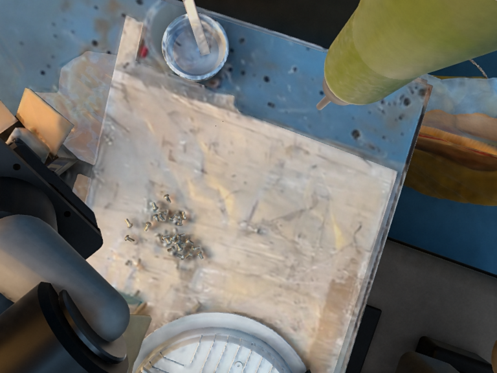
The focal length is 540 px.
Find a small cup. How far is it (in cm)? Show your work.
Pixel: (177, 50)
Edge pixels: (171, 22), (219, 69)
Apparent span = √((219 − 171)² + (69 − 22)²) = 67 px
True span ≈ 5.5 cm
Distance = focal length × true span / apparent span = 540 × 5.5 / 67 = 44.3 cm
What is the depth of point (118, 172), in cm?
46.9
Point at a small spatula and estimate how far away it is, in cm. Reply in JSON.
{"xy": [191, 6], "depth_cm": 43.9}
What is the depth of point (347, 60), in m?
0.205
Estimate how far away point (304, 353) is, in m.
0.473
